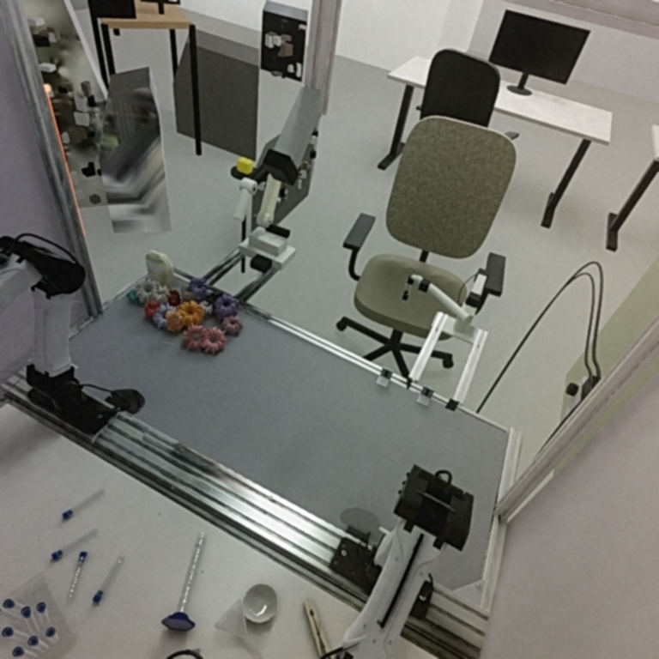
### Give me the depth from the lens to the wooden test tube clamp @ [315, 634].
85.3 cm

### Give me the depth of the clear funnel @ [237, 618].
82.3 cm

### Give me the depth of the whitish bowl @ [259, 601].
88.6 cm

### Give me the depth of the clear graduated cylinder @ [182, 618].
80.8 cm

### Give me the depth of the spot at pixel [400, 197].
207.5 cm

